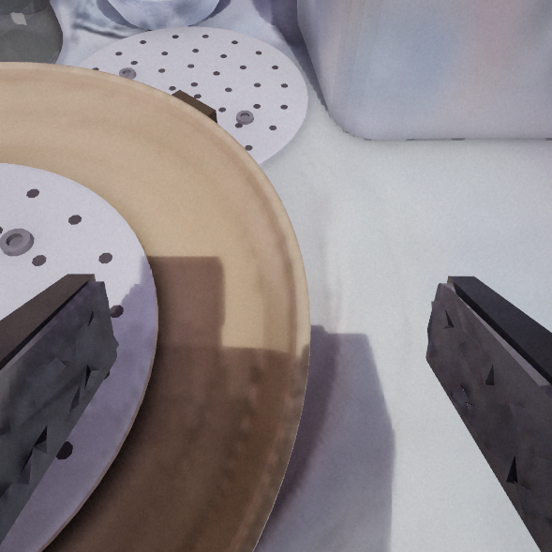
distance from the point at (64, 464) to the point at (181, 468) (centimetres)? 3.3 cm
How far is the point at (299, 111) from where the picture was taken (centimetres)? 27.6 cm
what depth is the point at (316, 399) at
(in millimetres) 180 mm
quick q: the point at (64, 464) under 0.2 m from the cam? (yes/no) yes
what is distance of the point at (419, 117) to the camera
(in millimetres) 252 mm
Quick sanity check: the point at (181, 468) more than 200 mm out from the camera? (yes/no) no
